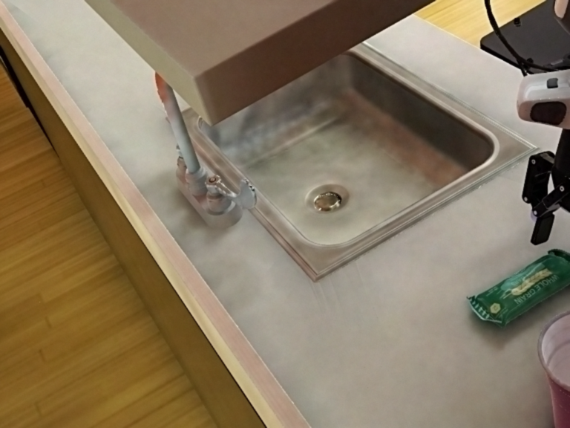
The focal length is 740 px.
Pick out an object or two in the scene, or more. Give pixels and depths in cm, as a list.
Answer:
- green snack bar (544, 271): 80.6 cm
- faucet handle (211, 185): 96.9 cm
- faucet spout (176, 125): 95.6 cm

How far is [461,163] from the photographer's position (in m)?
1.115

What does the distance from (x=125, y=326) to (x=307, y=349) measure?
1.364 metres

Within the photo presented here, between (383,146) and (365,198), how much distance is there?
0.413 feet

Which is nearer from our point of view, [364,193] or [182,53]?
[182,53]

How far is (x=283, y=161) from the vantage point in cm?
126.6

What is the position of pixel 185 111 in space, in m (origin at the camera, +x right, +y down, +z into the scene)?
(-0.166, -0.172, 1.236)

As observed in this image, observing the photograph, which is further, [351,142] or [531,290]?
[351,142]

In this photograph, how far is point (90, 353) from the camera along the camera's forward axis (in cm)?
204.3

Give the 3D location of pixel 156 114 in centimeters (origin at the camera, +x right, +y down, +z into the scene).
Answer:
(-21.8, -16.9, 125.0)

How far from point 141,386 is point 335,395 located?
1.256m

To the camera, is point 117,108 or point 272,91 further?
point 117,108

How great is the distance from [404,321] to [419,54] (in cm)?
55.7

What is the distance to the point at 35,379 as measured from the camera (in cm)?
201.4

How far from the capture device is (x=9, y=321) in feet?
7.225

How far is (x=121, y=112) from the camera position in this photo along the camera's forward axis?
1277 mm

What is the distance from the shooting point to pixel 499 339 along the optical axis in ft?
2.563

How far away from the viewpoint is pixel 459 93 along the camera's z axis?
1.117 meters
